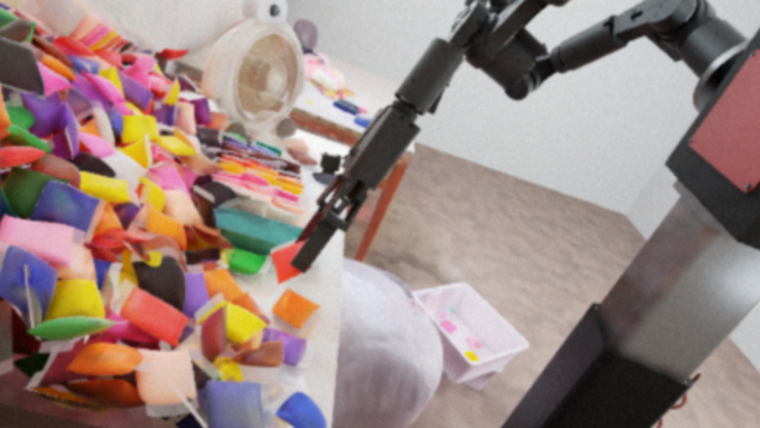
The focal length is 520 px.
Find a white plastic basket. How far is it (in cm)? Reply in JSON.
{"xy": [481, 324], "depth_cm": 188.7}
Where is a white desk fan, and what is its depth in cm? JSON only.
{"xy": [237, 83], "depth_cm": 99.1}
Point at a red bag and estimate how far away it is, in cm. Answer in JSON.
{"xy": [285, 252], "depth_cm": 69.1}
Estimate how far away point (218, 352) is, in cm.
50.5
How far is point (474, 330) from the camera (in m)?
1.91
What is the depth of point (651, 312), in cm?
82.6
